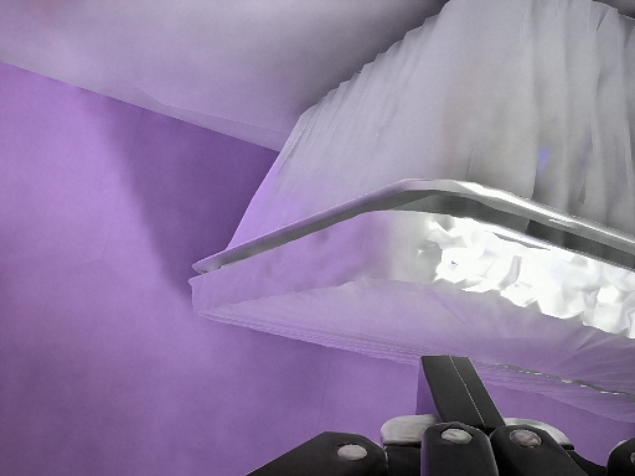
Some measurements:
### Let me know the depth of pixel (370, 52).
34.2cm.

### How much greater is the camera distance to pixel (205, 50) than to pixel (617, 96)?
12.4cm.

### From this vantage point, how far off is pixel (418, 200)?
22.0cm.

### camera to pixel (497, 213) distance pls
21.1cm.

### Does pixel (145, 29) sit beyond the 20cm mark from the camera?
Yes.

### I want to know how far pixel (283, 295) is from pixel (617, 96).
14.1cm.

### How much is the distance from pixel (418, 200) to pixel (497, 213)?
2.5cm.

